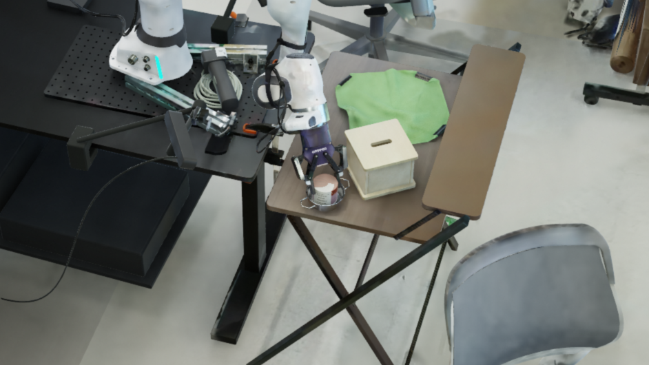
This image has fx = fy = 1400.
Depth comparison of pixel (269,36) and the grey chair @ (527,290): the farther is pixel (269,36).
Relative to the camera, the wooden box @ (373,152) sits at a depth of three hundred fifty-three centimetres.
In camera coordinates, pixel (243,44) has a depth of three hundred ninety-four centimetres.
Along the camera's viewing axis, the silver pot @ (323,208) is three hundred fifty-two centimetres out.
The real-world distance between the wooden box @ (373,152) and the grey chair @ (527,290) is approximately fifty-four centimetres.
The distance from the camera to pixel (483,122) comes out to three hundred fifty-nine centimetres.
